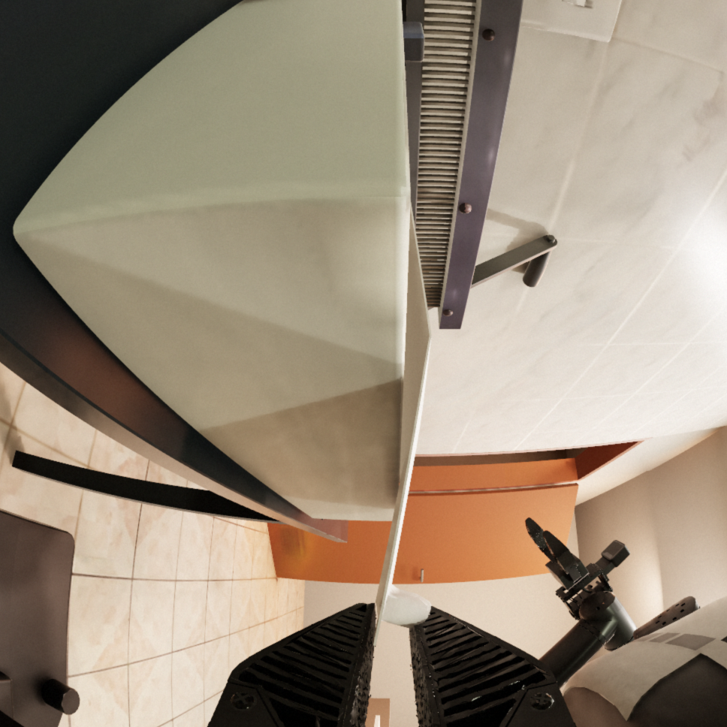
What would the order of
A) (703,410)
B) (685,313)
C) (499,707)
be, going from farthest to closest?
(703,410)
(685,313)
(499,707)

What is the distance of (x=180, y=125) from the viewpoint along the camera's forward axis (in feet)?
0.217

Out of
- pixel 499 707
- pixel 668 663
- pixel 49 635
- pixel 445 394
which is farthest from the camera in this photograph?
pixel 445 394

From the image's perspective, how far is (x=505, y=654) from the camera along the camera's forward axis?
0.076m

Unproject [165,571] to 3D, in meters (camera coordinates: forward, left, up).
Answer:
(1.312, 0.754, -0.800)

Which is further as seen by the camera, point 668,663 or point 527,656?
point 668,663

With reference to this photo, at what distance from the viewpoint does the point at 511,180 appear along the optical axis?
1.613 feet

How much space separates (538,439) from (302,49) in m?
1.670

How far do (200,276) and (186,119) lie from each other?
0.111 ft

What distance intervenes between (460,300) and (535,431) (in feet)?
3.966

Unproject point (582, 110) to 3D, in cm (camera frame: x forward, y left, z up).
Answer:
(37.9, -26.2, 30.1)

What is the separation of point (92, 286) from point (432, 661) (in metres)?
0.108

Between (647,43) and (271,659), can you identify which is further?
(647,43)

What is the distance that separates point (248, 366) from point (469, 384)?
1.021m

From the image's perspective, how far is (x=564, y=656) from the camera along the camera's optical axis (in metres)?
0.543

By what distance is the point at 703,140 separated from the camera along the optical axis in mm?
366

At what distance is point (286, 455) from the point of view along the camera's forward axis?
0.166 meters

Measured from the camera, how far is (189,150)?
6.0 cm

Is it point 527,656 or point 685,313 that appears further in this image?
point 685,313

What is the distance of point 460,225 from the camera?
0.320m

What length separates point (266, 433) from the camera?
142 millimetres

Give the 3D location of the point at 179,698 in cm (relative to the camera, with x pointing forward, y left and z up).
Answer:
(117.9, 76.8, -137.7)

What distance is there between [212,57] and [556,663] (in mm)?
855
